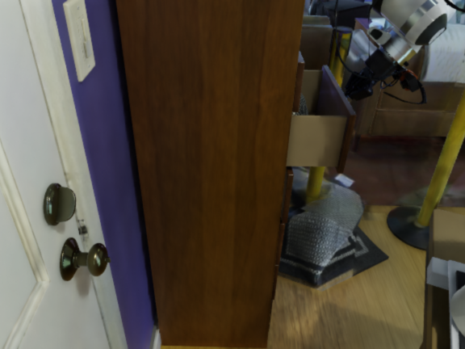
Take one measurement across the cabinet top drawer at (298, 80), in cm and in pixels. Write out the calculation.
Actual size ≈ 12.7 cm
Edges: (295, 112), (301, 57)
Size in pixels = sqrt((301 - 295)^2 + (112 - 57)^2) = 55 px
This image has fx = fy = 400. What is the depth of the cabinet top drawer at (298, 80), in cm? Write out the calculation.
Depth = focal length * actual size / size in pixels = 400 * 12.7 / 55 = 92.4 cm
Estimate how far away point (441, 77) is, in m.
2.315
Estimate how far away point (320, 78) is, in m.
1.256
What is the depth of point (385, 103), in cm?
243.5
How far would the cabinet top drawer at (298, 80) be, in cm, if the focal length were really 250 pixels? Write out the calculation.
Depth = focal length * actual size / size in pixels = 250 * 12.7 / 55 = 57.7 cm
